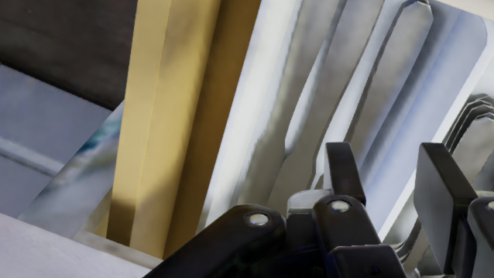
Say whether the spot at pixel <193, 111> is left of the gripper. (yes/no) Yes.
In the tool frame, what's the up-or-down component of the offset to the knife at <352, 46> from the tool axis? Answer in centimeters. Up 0.7 centimetres.
What is the depth gap between the gripper fingertips and the knife at <352, 46>, along the approach direction only? Answer in centimeters. Roughly 13.8 centimetres.
How much more must the gripper move forward for its fingers to be level with the spot at pixel <346, 100>? Answer in centimeters. Roughly 15.1 centimetres.
